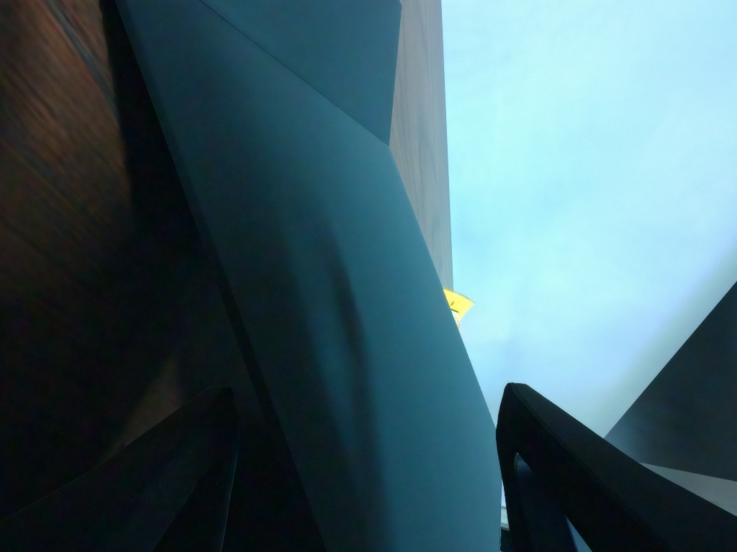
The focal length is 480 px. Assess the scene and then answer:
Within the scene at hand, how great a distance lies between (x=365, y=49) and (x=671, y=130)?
1.422ft

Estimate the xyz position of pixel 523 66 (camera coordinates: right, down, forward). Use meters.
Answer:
(0.157, -0.213, 0.483)

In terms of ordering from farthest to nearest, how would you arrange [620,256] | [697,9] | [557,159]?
[620,256]
[557,159]
[697,9]

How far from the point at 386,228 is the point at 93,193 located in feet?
0.395

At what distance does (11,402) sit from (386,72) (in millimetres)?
224

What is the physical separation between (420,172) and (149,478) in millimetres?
348

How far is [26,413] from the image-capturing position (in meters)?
0.079

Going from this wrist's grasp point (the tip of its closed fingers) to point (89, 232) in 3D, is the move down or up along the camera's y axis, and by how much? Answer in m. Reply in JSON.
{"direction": "up", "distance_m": 0.035}

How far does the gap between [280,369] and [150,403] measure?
45 millimetres

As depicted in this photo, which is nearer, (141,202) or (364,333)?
(141,202)

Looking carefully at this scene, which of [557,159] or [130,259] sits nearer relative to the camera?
[130,259]

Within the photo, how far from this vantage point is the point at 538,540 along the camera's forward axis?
8.0cm

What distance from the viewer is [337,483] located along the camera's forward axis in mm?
86

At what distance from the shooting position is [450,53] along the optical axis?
490mm

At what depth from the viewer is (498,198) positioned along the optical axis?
2.117 feet

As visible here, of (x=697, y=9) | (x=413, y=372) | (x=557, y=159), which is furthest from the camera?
(x=557, y=159)

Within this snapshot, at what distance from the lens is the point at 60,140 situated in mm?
80

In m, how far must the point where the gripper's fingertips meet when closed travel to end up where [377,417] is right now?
0.018

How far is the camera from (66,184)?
0.082m

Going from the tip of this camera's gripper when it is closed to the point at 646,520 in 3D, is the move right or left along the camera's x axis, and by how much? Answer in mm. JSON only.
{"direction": "right", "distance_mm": 29}

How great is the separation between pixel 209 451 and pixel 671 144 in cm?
58.8

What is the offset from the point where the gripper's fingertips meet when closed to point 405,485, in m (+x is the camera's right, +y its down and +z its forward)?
(0.009, 0.024, 0.018)

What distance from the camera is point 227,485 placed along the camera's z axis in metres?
0.089

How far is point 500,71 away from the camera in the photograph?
0.493 m

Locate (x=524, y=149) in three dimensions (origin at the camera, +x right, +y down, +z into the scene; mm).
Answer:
(186, -151, 568)

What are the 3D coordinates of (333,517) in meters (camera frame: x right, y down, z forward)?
(-0.006, 0.041, 0.080)
